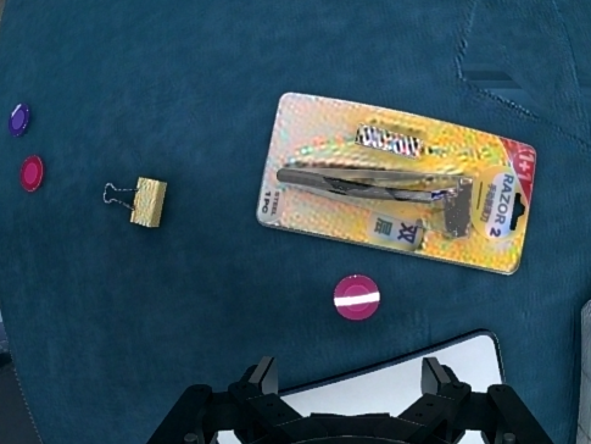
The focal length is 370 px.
Which sits nearest the claw tips: the packaged razor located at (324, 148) or the purple magnet located at (21, 112)?
a. the packaged razor b. the purple magnet
Answer:
a
Is the yellow binder clip located at (145, 199) inside 300mm of the manipulator's finger tips?
a. No b. Yes
Answer:
b
how far till the fingertips are even with pixel (144, 400)
a. 118mm b. 187mm c. 47mm d. 74mm
Answer:
c
Range to the pink magnet located at (364, 294)?
a. 242mm b. 111mm
Answer:
a
Is the arm lined up on the pink magnet located at (364, 294), give or take 20mm?
a. No b. Yes
Answer:
a
Say how far the tool tip is from pixel (27, 57).
a. 267mm b. 871mm c. 396mm d. 588mm
Answer:
c
Horizontal alignment with pixel (144, 400) requires moving which way, left or right?
a. left b. right
Answer:
a
Find: distance between gripper tips and pixel (139, 238).
a. 115mm b. 412mm c. 176mm d. 270mm
Answer:
c
